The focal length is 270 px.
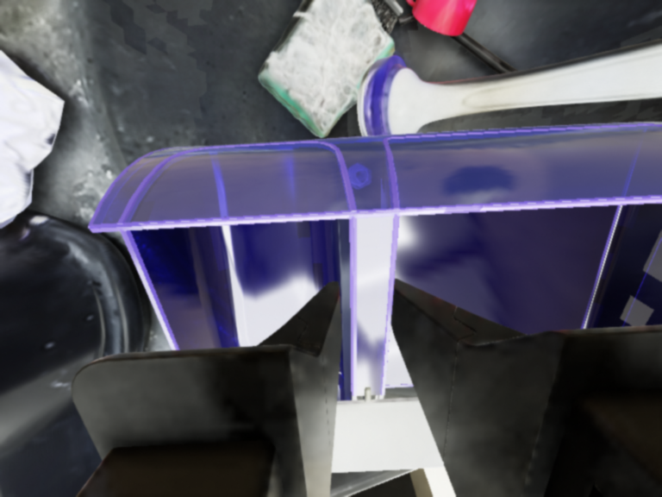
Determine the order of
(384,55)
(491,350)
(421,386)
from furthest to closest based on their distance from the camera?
1. (384,55)
2. (421,386)
3. (491,350)

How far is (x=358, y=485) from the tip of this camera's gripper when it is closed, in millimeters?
202

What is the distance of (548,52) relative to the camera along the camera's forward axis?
0.267 m

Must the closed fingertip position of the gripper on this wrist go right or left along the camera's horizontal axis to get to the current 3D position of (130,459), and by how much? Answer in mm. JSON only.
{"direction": "left", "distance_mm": 38}

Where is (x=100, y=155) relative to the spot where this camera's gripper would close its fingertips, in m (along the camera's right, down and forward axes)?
(-0.145, -0.072, 0.047)

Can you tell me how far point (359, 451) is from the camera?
110mm

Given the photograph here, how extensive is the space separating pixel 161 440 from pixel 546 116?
39.0cm

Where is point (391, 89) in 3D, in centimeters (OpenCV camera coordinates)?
(5.7, -14.9, 24.9)

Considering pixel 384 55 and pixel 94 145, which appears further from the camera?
pixel 384 55

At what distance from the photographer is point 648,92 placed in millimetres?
181

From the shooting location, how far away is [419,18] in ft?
0.808

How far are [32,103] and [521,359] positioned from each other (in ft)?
0.688

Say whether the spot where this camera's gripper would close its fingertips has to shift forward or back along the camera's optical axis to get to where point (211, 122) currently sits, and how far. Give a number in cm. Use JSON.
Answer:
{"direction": "forward", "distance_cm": 11.8}

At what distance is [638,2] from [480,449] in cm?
37.6

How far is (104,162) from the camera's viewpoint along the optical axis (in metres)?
0.156

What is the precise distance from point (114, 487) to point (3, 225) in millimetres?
203

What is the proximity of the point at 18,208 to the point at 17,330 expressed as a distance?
64 mm

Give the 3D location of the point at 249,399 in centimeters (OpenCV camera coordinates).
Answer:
(-1.1, 2.0, 3.5)

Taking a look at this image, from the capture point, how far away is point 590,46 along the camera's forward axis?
9.84 inches

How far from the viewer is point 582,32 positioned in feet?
0.818

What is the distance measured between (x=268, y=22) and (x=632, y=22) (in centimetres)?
31.6

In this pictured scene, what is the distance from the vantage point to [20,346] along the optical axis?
12.6cm

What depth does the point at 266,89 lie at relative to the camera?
0.854 feet

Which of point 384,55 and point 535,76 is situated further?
point 384,55

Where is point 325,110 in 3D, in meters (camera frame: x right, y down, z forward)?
(-0.006, -0.141, 0.272)

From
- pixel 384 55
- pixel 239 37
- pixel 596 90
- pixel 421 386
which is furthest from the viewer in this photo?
pixel 384 55

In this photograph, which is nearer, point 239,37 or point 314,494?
point 314,494
